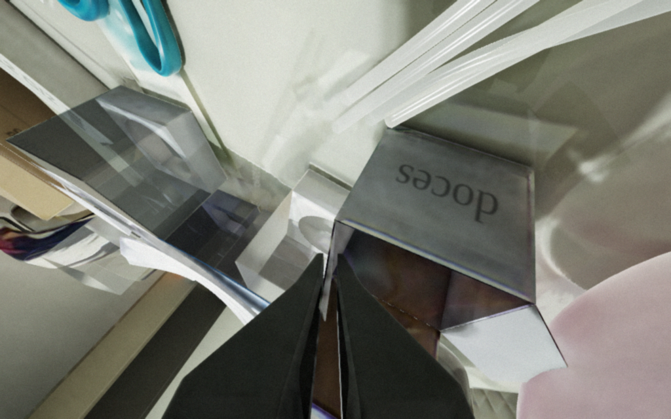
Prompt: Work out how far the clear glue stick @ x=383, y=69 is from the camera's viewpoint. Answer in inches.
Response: Along the camera's viewing axis, the clear glue stick @ x=383, y=69 is 3.9 inches out.

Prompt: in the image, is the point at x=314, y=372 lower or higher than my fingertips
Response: The point at x=314, y=372 is lower in the image.

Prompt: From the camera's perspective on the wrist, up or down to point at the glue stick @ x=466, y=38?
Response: For pointing at the glue stick @ x=466, y=38, the required shift in the wrist image is up.

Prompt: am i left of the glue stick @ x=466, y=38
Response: Yes.

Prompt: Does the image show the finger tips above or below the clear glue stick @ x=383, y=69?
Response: The finger tips appear below the clear glue stick @ x=383, y=69 in the image.

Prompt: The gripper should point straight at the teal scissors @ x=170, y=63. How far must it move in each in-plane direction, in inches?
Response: Getting the TCP in line with the teal scissors @ x=170, y=63 takes 4.3 inches to the left and 3.6 inches up.

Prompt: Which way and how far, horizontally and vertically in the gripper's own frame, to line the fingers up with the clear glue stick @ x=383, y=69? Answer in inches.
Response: The sideways and vertical offset from the gripper's axis to the clear glue stick @ x=383, y=69 is 0.9 inches to the right and 3.4 inches up.

